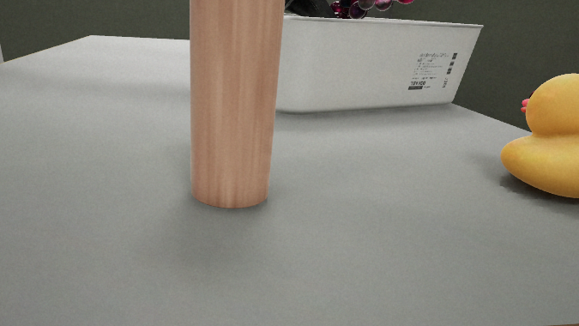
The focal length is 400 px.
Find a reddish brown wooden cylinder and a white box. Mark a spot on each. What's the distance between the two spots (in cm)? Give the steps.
Reddish brown wooden cylinder: pixel (238, 115), depth ≈ 18.5 cm
White box: pixel (407, 66), depth ≈ 42.2 cm
Offset across the image ≈ 20.2 cm
Depth offset = 42.2 − 18.5 = 23.7 cm
Total distance = √(offset across the image² + depth offset²) = √(20.2² + 23.7²) = 31.1 cm
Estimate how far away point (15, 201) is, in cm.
20.0
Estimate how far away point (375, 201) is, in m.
0.226
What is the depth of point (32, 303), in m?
0.135
